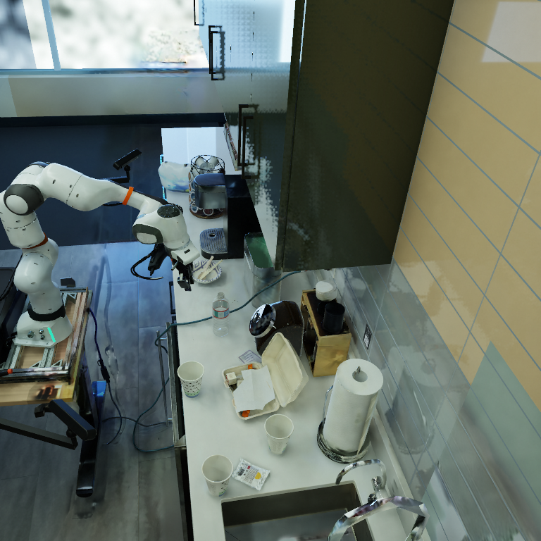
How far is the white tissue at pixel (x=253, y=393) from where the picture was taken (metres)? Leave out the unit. 1.9
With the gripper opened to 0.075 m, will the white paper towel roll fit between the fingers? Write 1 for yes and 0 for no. 0
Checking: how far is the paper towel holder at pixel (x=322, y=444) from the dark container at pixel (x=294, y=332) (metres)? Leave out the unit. 0.4
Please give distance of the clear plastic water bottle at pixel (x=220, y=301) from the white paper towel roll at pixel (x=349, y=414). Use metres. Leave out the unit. 0.7
